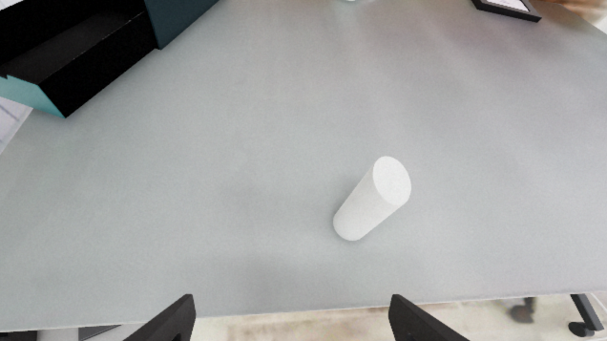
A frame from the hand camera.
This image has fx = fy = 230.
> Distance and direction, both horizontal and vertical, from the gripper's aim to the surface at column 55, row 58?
30.7 cm left / 14.4 cm up
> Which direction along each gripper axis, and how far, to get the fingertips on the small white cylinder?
6.3 cm right / 3.0 cm up / 6.3 cm forward
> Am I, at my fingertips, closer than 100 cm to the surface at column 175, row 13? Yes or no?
Yes
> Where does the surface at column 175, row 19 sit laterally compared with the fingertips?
17.1 cm left
